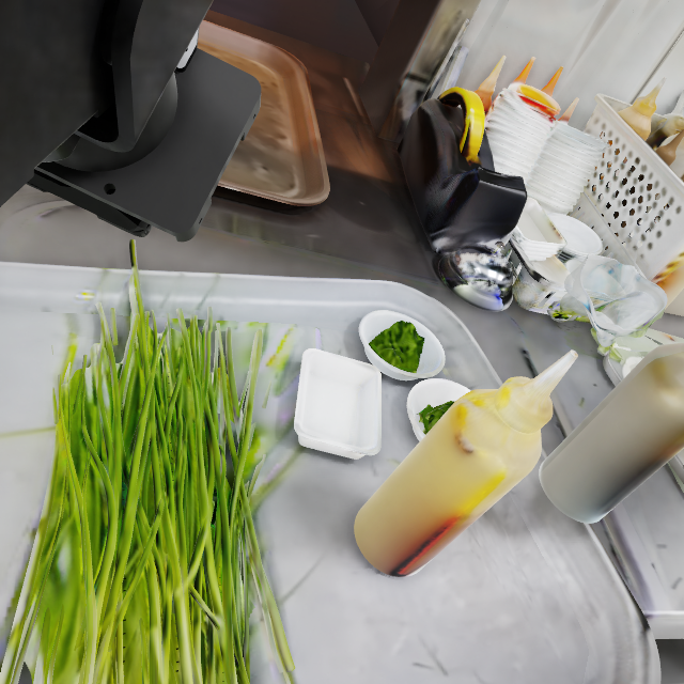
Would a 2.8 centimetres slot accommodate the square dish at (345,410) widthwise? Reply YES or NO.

NO.

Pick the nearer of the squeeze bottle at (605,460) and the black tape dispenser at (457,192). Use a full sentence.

Of the squeeze bottle at (605,460) and the black tape dispenser at (457,192), the one in front from the camera's view is the squeeze bottle.

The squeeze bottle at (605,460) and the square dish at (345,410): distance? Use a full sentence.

In the real scene, the squeeze bottle at (605,460) and the square dish at (345,410) are separated by 17.7 centimetres, point to point.

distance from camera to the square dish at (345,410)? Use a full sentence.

Relative to the camera, the square dish at (345,410) sits at a depth of 50.9 centimetres.

